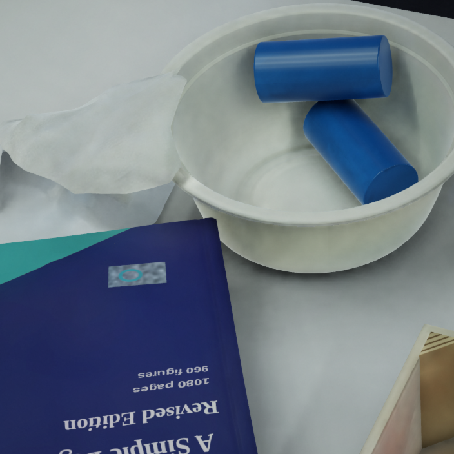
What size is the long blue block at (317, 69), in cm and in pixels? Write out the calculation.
Actual size: about 6.5 cm
Edge pixels: (254, 73), (392, 65)
Size in pixels = sqrt((392 - 254)^2 + (73 - 65)^2) = 138 px
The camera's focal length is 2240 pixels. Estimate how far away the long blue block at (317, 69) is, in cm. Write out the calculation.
Depth = focal length * actual size / size in pixels = 2240 * 6.5 / 138 = 105.5 cm
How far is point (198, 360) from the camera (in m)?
0.937
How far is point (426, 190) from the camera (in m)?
0.978
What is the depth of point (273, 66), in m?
1.052
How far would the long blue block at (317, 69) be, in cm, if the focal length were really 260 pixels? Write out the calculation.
Depth = focal length * actual size / size in pixels = 260 * 6.5 / 138 = 12.2 cm
